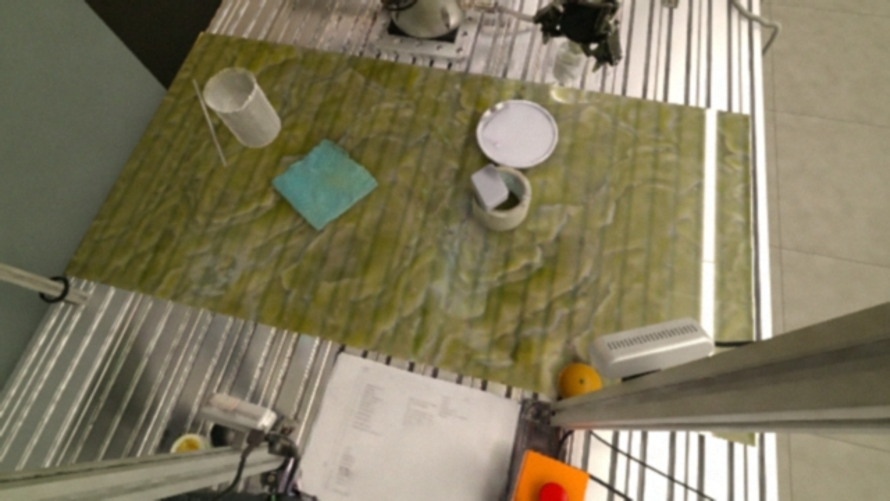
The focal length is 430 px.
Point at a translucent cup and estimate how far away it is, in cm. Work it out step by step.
Position in the image: (251, 102)
Opposite edges: (226, 123), (261, 91)
Size in pixels = sqrt((261 - 226)^2 + (123 - 91)^2) = 47 px
Actual size ≈ 8.7 cm
Depth = focal length * actual size / size in pixels = 430 * 8.7 / 47 = 79.6 cm
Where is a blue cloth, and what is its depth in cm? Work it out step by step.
Position in the image: (334, 191)
Opposite edges: (294, 208), (353, 160)
Size in pixels = sqrt((353 - 294)^2 + (208 - 160)^2) = 76 px
Actual size ≈ 14.5 cm
Depth = focal length * actual size / size in pixels = 430 * 14.5 / 76 = 82.0 cm
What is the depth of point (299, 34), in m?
0.987
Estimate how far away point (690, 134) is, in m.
0.819
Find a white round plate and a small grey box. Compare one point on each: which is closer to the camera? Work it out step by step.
White round plate: at (516, 131), depth ≈ 82.9 cm
Small grey box: at (488, 199), depth ≈ 70.2 cm
Compare the depths: 70.2 < 82.9
Closer to the camera: small grey box
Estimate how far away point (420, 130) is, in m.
0.856
